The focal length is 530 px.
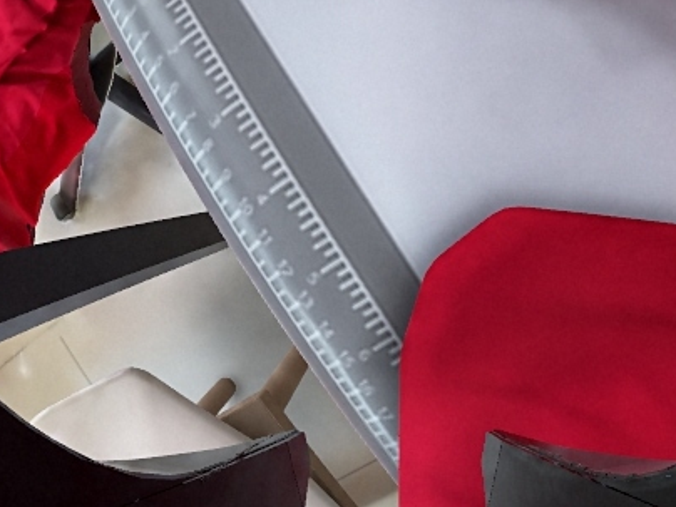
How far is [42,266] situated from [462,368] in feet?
1.244

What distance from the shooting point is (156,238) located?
599 millimetres

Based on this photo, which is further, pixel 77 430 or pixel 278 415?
pixel 278 415

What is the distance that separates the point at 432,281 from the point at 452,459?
5.1 cm

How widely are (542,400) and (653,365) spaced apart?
1.32 inches

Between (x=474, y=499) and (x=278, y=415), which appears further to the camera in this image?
(x=278, y=415)

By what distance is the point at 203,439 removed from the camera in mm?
466

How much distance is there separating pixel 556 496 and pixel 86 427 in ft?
1.713

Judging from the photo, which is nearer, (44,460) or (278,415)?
(44,460)

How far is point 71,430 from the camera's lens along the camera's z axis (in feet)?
1.581

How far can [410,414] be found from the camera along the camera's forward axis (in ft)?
0.455

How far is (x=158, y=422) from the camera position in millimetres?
462

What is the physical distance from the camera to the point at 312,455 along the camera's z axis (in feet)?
1.866

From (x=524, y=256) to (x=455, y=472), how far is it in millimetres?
64

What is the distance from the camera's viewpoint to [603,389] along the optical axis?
0.130m

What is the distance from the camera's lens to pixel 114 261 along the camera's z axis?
49.5 cm

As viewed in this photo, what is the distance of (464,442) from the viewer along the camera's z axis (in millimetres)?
137

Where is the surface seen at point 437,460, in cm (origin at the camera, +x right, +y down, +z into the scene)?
(2.7, 5.8, 13.9)

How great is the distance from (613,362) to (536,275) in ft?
0.112

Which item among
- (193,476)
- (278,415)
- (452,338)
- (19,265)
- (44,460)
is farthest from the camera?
(278,415)

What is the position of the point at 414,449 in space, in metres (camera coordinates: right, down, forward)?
(0.020, 0.055, 0.140)

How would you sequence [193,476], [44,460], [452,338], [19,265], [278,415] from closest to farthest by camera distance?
[44,460] < [193,476] < [452,338] < [19,265] < [278,415]

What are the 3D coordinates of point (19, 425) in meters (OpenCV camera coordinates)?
(-0.022, 0.012, 0.030)
